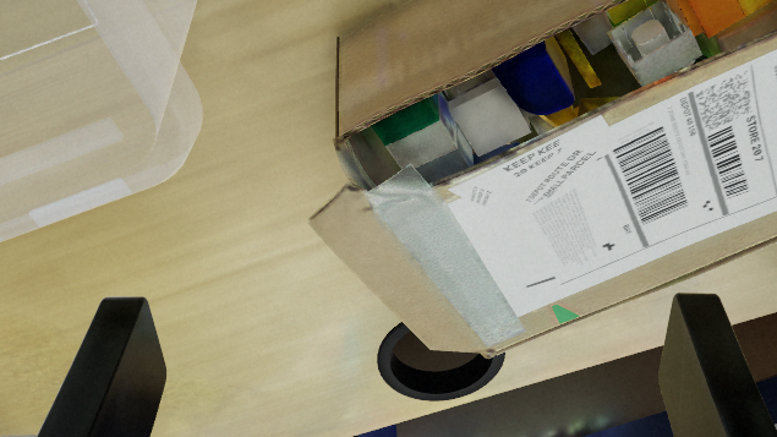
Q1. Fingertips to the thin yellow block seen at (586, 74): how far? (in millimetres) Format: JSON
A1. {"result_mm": 272}

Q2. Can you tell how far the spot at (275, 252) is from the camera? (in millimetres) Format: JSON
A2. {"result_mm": 505}

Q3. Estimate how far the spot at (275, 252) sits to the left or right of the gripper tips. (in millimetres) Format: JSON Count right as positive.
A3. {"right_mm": -95}

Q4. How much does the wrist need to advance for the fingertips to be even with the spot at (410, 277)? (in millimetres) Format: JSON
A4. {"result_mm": 163}

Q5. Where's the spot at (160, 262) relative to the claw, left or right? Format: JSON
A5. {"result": "left"}

